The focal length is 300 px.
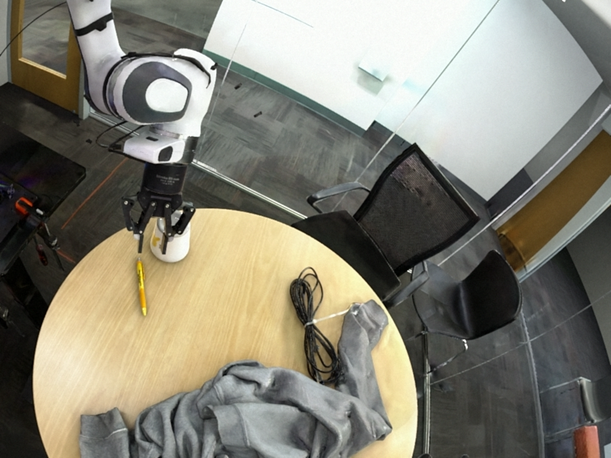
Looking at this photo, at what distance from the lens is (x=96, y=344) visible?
0.461 m

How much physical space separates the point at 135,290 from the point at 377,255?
1.092 meters

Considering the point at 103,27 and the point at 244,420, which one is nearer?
the point at 103,27

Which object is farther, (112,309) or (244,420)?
(112,309)

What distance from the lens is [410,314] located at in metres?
2.008

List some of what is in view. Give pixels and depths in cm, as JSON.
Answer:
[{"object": "chair", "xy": [385, 224], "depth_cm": 144.9}, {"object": "black coiled cable", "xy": [307, 318], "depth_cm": 69.0}]

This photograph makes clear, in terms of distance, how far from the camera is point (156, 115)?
356 millimetres

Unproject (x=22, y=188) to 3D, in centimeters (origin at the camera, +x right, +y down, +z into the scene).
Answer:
(-65.7, -9.5, 48.8)

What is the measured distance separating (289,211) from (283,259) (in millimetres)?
1233

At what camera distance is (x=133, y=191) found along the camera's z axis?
5.127 feet

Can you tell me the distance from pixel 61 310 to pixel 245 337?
0.402 m

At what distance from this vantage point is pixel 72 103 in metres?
1.587

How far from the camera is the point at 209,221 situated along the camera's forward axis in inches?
30.54

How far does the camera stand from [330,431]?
510 millimetres

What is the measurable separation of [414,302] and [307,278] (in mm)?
821

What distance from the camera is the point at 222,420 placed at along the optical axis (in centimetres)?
40.9

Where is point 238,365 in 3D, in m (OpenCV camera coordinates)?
(-0.131, 0.269, 0.547)

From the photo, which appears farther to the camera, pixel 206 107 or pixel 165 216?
pixel 165 216
